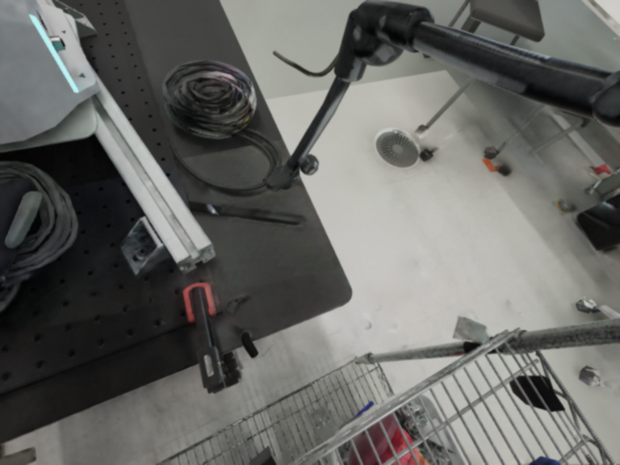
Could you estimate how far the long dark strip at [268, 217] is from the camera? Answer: 39.6 cm
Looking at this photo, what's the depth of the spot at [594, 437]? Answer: 39.5 cm
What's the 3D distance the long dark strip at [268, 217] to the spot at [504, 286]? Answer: 131.8 cm
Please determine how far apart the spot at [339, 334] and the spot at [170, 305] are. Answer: 86.5 cm
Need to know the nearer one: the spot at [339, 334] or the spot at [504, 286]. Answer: the spot at [339, 334]
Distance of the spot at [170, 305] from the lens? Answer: 32.2 cm
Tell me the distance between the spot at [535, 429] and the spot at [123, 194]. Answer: 147.7 cm
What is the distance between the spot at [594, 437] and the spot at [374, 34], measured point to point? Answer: 55.4 cm
